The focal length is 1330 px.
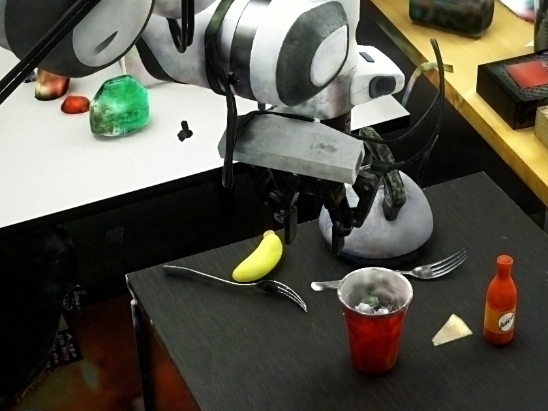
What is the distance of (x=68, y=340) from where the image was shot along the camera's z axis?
2298mm

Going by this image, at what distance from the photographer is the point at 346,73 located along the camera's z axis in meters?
1.246

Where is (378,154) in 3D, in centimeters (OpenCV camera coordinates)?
(12.2, -5.9, 155.5)

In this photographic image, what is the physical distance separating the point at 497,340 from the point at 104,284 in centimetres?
143.2

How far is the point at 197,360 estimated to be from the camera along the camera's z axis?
148.5cm

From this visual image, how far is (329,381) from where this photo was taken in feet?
4.759

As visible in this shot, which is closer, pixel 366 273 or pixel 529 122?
pixel 366 273

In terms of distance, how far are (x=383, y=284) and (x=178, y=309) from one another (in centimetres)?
25.6

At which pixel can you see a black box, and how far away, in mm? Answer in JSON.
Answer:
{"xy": [504, 83], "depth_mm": 1811}

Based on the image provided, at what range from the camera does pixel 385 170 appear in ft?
3.963

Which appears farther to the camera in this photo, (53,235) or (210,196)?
(210,196)

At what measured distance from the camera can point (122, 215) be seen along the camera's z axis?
297.6 cm

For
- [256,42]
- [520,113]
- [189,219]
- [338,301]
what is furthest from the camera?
[189,219]

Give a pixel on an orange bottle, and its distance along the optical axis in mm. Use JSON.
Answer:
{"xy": [501, 329], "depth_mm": 1473}

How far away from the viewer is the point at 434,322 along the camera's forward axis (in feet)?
4.998

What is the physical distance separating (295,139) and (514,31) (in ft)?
2.889

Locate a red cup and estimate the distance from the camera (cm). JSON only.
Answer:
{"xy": [365, 331], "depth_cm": 141.1}

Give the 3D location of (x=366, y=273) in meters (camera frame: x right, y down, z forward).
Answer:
(0.101, 0.074, 1.449)

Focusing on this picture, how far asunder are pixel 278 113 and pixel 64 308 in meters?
1.558

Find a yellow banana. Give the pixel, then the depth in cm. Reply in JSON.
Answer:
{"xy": [259, 269], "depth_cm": 157.9}

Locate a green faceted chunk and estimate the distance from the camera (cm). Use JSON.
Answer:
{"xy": [126, 98], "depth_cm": 196.7}

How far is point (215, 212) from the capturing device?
9.758 feet
